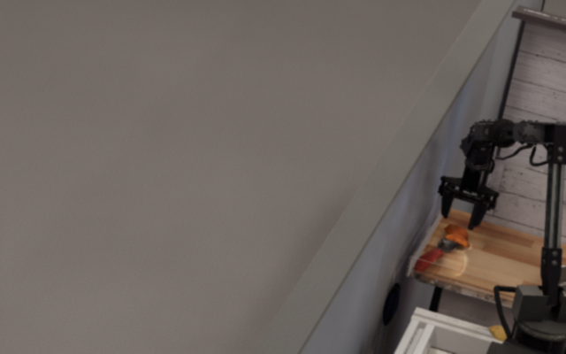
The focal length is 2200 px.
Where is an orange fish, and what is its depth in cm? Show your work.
Pixel: (457, 231)
Endpoints: (443, 228), (467, 239)
Size in the image = sqrt((467 - 443)^2 + (239 - 228)^2) = 26 px
Physical size ≈ 4.6 cm
Distance = focal length * physical size / size in the image = 2200 * 4.6 / 26 = 389.2 cm
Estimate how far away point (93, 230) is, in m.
4.698
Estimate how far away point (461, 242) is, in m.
3.736
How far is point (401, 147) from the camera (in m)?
3.562
